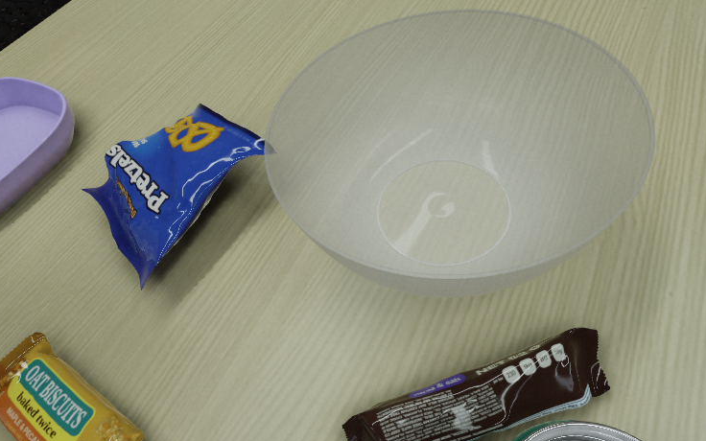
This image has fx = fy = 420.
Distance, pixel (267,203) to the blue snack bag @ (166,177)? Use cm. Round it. approx. 7cm
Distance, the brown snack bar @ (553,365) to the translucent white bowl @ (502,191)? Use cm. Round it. approx. 13cm
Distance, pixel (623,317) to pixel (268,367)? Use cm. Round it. approx. 21cm
